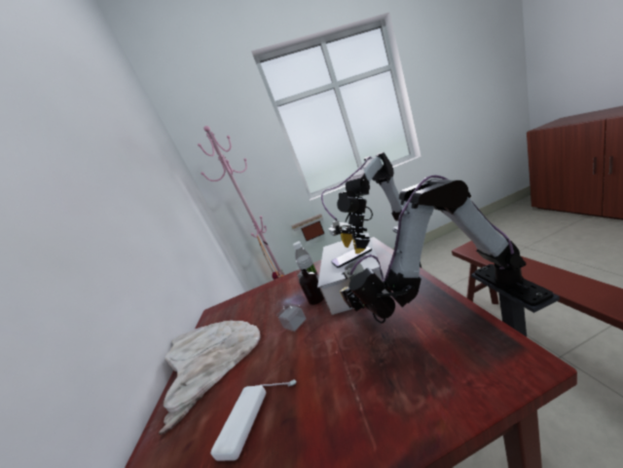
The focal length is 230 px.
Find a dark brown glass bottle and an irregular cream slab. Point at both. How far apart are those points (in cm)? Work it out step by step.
Dark brown glass bottle: at (310, 282), depth ≈ 90.3 cm
Irregular cream slab: at (222, 348), depth ≈ 84.2 cm
Difference in the image plane ≈ 38.4 cm
Depth difference = 90.3 - 84.2 = 6.1 cm
Total distance = sqrt(difference in the image plane^2 + depth difference^2) = sqrt(38.4^2 + 6.1^2) = 38.9 cm
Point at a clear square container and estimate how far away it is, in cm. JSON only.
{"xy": [296, 316], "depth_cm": 83.2}
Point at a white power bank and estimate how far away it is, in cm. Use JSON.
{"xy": [236, 428], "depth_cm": 53.6}
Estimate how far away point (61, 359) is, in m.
0.559
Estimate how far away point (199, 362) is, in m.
0.766
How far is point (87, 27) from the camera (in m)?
1.304
